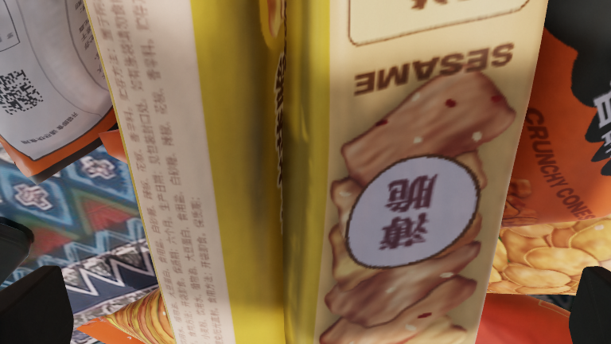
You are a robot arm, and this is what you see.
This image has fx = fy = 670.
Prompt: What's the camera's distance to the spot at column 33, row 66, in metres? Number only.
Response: 0.15

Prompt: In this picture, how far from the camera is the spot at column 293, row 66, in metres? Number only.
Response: 0.12

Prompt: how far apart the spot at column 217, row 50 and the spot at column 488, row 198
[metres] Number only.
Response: 0.06

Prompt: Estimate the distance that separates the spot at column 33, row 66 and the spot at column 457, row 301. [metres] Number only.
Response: 0.11

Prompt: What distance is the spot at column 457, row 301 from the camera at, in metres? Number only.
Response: 0.15

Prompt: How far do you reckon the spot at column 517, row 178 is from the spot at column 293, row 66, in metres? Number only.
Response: 0.06

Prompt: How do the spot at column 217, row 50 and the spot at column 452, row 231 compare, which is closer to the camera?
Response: spot at column 217, row 50

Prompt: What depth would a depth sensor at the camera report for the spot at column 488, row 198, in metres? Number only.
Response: 0.13

